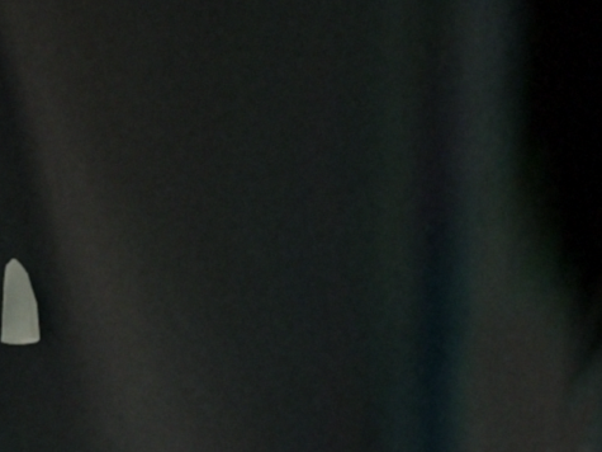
Q1. How far off is the spot at x=328, y=417 from the spot at x=589, y=385? Give it in centimeters. Digits only.
A1. 2.5

Q2. How far off is the spot at x=285, y=66 from the spot at x=563, y=98? Give it in centimeters. Digits only.
A2. 2.6

Q3. How far off is the spot at x=85, y=37 from the spot at x=312, y=8? Give it in centimeters. Digits only.
A3. 3.9

Q4. Tell me how far into the scene the spot at x=312, y=8 sits, measured from the camera. Give it in centimeters. Digits only.
A4. 13.8

Q5. Checking: how far is the spot at x=589, y=385 from my camera right now? Give it in centimeters. Digits only.
A5. 13.5

